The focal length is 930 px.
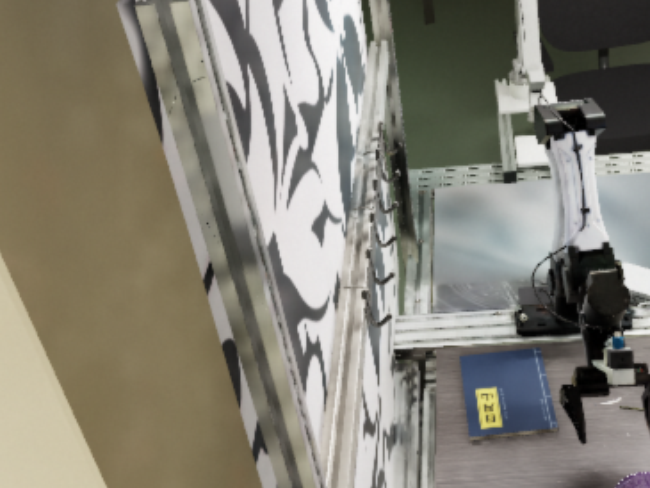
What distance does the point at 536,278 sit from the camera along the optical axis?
172.3cm

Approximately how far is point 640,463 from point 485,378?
292mm

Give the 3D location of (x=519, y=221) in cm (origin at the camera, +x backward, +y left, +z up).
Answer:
(-188.1, -39.9, 4.6)

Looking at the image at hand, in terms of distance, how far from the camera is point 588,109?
4.531 ft

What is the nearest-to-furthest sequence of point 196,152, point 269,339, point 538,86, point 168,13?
point 168,13 < point 196,152 < point 269,339 < point 538,86

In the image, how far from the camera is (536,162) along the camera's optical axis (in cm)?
202.2

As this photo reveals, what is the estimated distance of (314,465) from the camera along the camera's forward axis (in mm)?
715

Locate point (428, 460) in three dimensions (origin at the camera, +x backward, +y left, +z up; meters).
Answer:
(-1.431, -0.160, -0.336)

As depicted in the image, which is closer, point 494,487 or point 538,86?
point 494,487

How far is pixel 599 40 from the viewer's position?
2.903 m

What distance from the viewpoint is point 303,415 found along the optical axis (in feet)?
2.290

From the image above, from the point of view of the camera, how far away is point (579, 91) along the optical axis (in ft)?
9.455

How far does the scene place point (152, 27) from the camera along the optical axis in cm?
50.4

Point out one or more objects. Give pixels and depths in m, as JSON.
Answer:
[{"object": "dark blue book", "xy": [506, 406], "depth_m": 1.462}]

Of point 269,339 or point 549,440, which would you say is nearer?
point 269,339

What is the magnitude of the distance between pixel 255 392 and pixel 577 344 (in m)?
1.025

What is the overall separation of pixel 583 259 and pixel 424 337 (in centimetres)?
38.6

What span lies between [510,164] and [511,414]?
738mm
